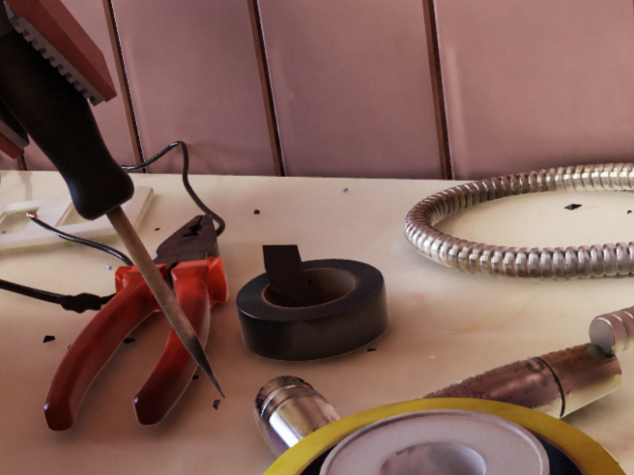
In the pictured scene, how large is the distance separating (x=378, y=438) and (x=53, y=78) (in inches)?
5.18

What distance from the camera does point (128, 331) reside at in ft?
1.64

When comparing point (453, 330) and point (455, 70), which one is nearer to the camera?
point (453, 330)

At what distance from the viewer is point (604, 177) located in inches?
23.12

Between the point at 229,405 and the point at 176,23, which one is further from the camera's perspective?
the point at 176,23

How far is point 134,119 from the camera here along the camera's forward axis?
0.75 meters

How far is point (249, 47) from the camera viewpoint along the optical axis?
680mm

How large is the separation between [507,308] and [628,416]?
101mm

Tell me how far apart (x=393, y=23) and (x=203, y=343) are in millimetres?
247

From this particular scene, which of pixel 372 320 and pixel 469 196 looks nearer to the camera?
pixel 372 320

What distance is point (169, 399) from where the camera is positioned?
1.395 ft

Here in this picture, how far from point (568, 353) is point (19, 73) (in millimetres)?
208

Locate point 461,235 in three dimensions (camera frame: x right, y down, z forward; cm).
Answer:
(7.3, -0.1, 56.6)

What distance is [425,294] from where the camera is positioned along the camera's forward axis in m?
0.51

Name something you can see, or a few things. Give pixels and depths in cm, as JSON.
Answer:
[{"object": "black tape roll", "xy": [341, 304], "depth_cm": 46.1}, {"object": "red handled pliers", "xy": [93, 359], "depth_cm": 46.3}]

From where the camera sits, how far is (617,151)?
595mm

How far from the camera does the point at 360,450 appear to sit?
0.28 meters

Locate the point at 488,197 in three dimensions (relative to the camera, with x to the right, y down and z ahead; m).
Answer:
(0.093, -0.022, 0.605)
